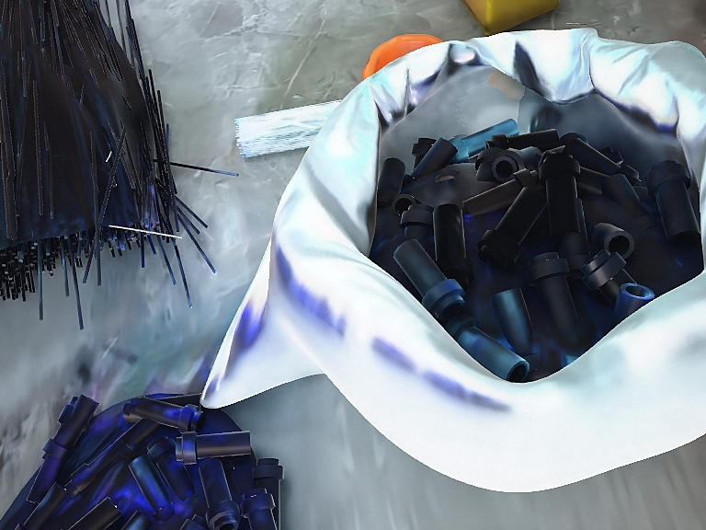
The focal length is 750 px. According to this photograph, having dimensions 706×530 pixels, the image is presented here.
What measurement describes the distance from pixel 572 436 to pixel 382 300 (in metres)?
0.113

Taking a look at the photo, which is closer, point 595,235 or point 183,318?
point 595,235

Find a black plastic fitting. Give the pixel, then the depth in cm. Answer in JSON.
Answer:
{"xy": [561, 179], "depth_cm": 45.6}

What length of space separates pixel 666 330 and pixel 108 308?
1.450ft

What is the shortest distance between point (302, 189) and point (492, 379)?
0.579ft

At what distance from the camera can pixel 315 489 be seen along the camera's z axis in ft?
1.725

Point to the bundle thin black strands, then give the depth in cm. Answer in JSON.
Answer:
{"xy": [54, 157], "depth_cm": 60.4}

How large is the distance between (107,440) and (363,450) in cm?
19.2

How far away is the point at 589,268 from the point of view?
0.420 metres

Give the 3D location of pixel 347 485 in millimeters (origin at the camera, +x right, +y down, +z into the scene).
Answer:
(-4, 154, 524)

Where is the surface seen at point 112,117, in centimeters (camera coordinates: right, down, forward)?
(-20.3, -12.5, 63.3)

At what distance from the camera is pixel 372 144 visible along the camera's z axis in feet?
1.651

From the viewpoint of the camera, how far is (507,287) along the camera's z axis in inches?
17.19

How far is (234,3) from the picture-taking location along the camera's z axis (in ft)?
2.509

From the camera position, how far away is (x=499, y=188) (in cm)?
47.8

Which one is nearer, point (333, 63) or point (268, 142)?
point (268, 142)

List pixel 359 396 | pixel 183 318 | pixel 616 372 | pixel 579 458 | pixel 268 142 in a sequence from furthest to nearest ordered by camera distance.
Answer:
1. pixel 268 142
2. pixel 183 318
3. pixel 359 396
4. pixel 579 458
5. pixel 616 372

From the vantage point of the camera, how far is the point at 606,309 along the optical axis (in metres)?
0.424

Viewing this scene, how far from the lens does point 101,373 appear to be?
593 mm
